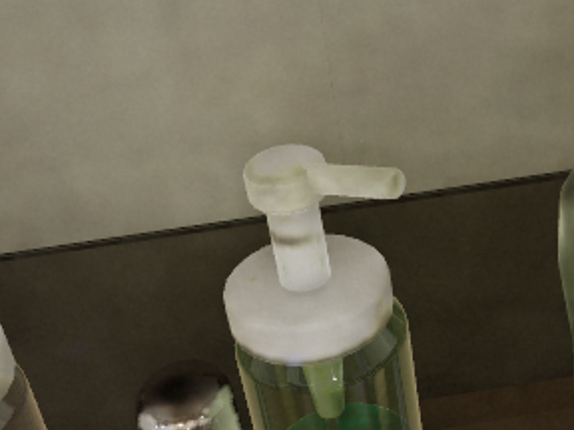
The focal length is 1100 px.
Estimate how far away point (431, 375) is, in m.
0.483
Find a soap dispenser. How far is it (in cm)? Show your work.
Location: (351, 397)
Edges: (235, 355), (410, 341)
Span in the image = sqrt((410 - 235)**2 + (355 - 341)**2) = 176 px
Physical span ~ 6.2 cm
Depth = focal length * physical span / span in the image = 1100 * 6.2 / 176 = 38.8 cm
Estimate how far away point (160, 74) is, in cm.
39.5
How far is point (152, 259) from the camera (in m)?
0.435
